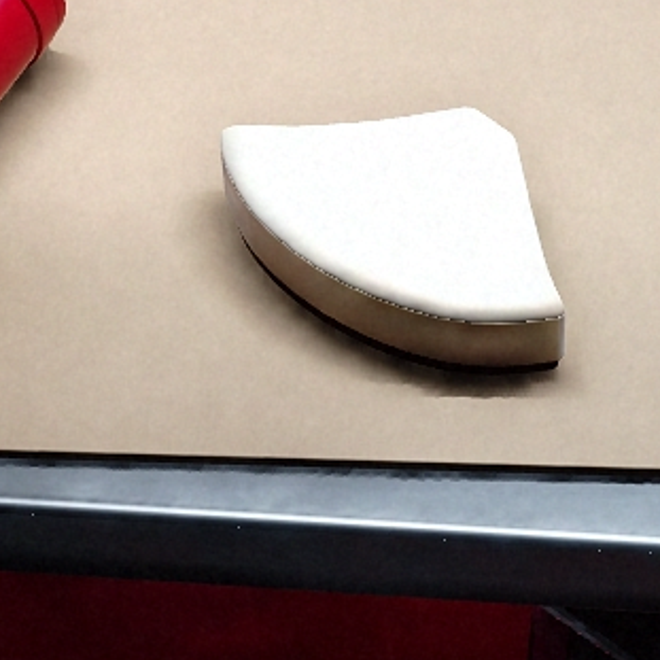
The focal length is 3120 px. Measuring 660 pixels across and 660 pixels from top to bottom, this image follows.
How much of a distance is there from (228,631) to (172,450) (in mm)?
850

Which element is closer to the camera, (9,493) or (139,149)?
(9,493)

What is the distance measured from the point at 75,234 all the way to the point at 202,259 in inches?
0.93

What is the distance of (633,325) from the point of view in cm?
52.5

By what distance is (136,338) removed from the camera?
529 mm

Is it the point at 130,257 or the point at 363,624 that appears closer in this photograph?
the point at 130,257

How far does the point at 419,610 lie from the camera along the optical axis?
1.32 metres

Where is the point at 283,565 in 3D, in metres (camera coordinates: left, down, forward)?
(0.008, 0.039, 0.511)

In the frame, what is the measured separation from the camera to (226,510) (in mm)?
507

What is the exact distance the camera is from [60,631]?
1370mm

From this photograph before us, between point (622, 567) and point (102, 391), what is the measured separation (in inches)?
3.61

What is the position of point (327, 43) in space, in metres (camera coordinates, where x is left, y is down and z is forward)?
(0.000, -0.053, 0.575)

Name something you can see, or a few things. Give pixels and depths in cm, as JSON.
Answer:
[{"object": "white fan shaped block", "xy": [427, 281], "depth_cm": 51.4}]

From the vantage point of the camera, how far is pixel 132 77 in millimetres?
571

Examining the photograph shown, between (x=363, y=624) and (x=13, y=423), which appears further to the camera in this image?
(x=363, y=624)

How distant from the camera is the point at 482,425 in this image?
20.16 inches

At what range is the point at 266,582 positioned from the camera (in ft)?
1.69
